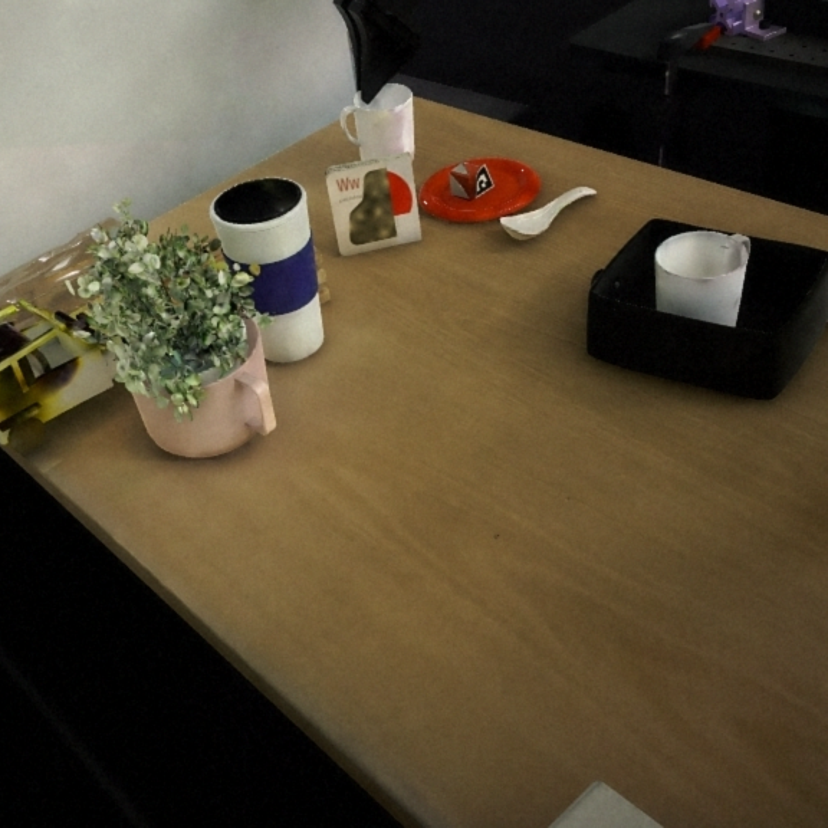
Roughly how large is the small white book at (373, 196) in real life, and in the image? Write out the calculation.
Actual size ≈ 10.1 cm
Endpoints: (366, 159), (383, 247)
Size in pixels = √((383 − 366)² + (247 − 159)²) = 90 px
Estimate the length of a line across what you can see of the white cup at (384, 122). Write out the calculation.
Actual size ≈ 8.4 cm
Endpoints: (341, 122), (413, 122)
Size in pixels = 413 − 341 = 72 px
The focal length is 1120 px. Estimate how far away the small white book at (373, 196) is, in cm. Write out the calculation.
Depth = focal length × actual size / size in pixels = 1120 × 10.1 / 90 = 125.7 cm
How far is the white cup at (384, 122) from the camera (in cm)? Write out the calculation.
Depth = focal length × actual size / size in pixels = 1120 × 8.4 / 72 = 130.7 cm
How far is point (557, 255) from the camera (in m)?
1.145
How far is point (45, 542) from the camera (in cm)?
201.7
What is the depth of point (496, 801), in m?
0.694
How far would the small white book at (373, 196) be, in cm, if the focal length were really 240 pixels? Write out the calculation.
Depth = focal length × actual size / size in pixels = 240 × 10.1 / 90 = 26.9 cm
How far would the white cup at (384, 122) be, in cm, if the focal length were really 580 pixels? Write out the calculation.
Depth = focal length × actual size / size in pixels = 580 × 8.4 / 72 = 67.7 cm
